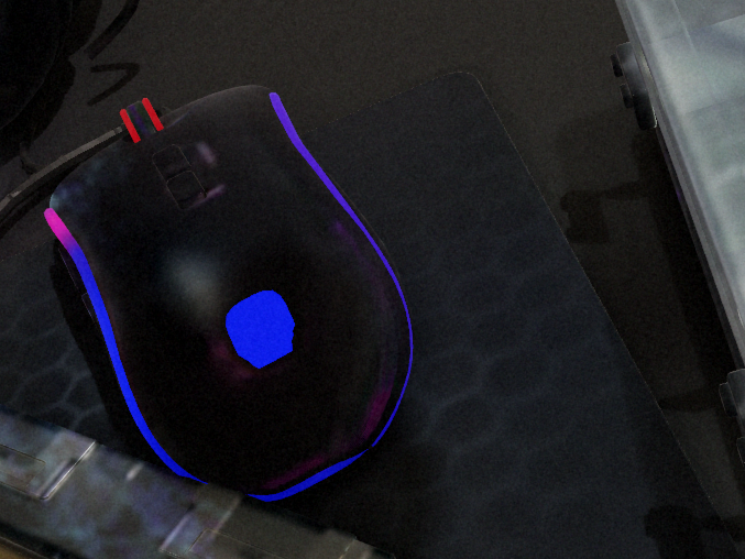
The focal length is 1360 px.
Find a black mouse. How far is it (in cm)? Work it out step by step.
Position in the image: (262, 397)
Edge pixels: (106, 351), (373, 230)
Apparent size = √((373 - 106)² + (351 - 230)²) = 293 px
Physical size ≈ 5.8 cm
Distance = focal length · physical size / apparent size = 1360 · 5.8 / 293 = 26.9 cm
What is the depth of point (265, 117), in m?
0.300
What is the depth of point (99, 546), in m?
0.259
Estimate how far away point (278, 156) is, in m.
0.282
